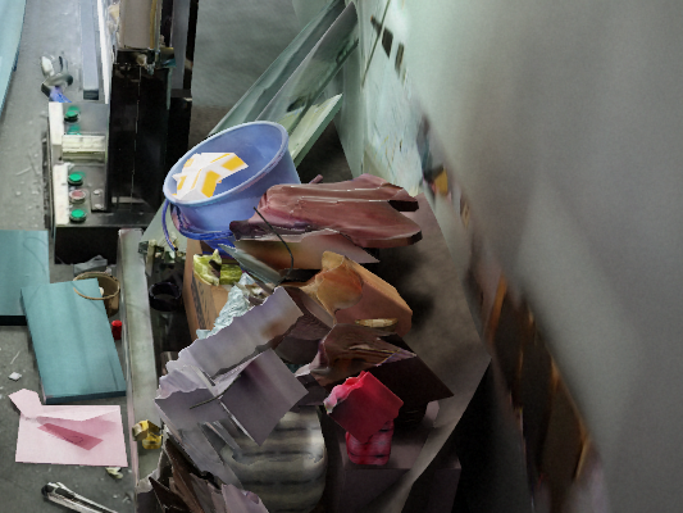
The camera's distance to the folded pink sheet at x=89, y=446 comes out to 2.15 m.
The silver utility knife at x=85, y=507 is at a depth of 2.03 m.
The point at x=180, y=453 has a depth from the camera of 1.83 m.
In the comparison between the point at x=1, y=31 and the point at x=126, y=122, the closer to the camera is the point at x=126, y=122.
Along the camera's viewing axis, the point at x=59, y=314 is 2.36 m out.
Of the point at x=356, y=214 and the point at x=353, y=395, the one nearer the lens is the point at x=353, y=395.
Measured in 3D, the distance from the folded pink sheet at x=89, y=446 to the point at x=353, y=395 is 0.55 m.
